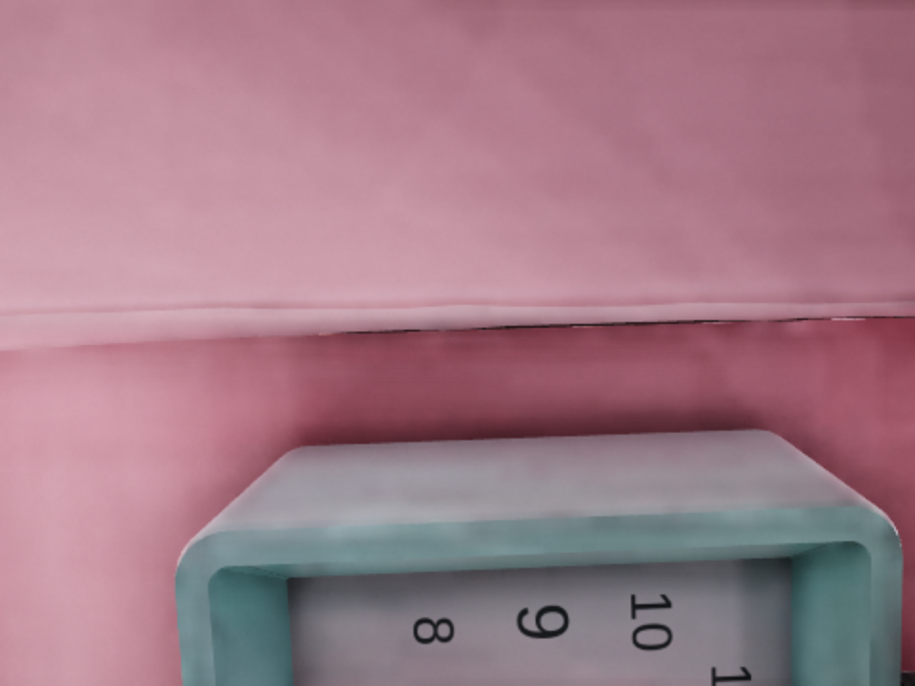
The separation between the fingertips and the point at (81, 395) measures 65mm.
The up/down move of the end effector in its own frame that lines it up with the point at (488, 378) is 32mm up.
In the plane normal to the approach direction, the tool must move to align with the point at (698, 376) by 17mm to the right and 32mm up.
